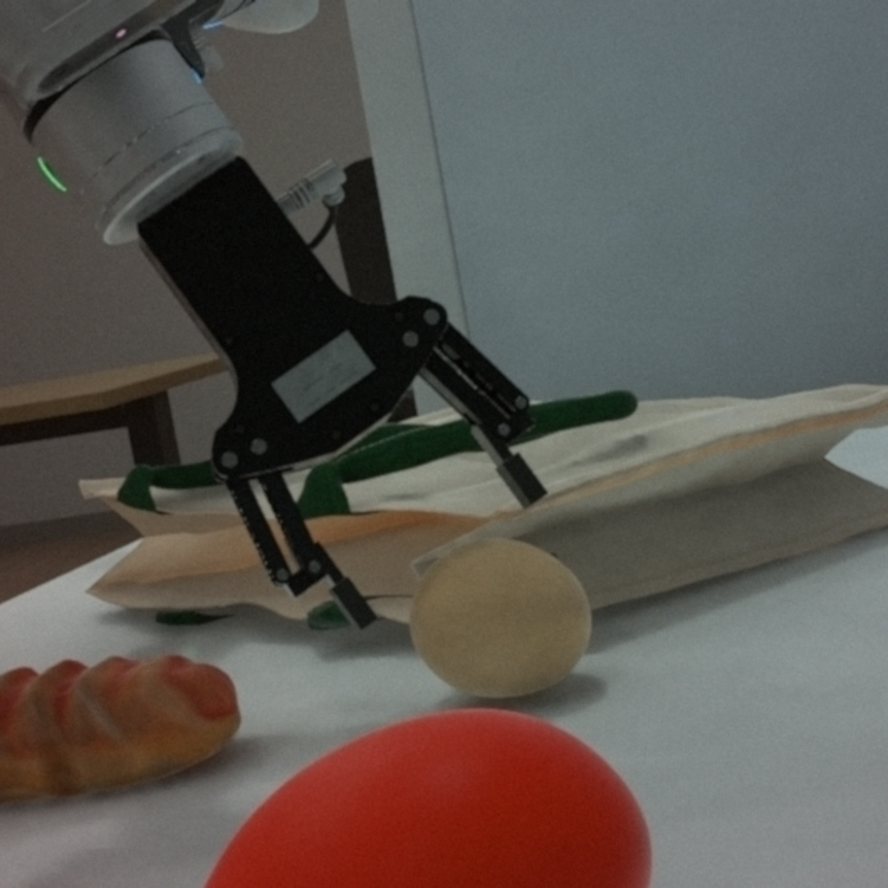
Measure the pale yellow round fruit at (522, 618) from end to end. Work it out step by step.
Actual span ≈ 5.7 cm
Endpoints: (409, 618), (590, 618)
Apparent span = 590 − 409 = 181 px
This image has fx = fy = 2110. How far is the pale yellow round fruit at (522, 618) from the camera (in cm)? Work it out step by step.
Depth = focal length × actual span / apparent span = 2110 × 5.7 / 181 = 66.4 cm
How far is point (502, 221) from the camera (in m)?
1.408
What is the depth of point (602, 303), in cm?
141.4
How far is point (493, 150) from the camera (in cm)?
140.3
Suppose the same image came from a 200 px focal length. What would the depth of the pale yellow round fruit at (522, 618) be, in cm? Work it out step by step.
Depth = focal length × actual span / apparent span = 200 × 5.7 / 181 = 6.3 cm
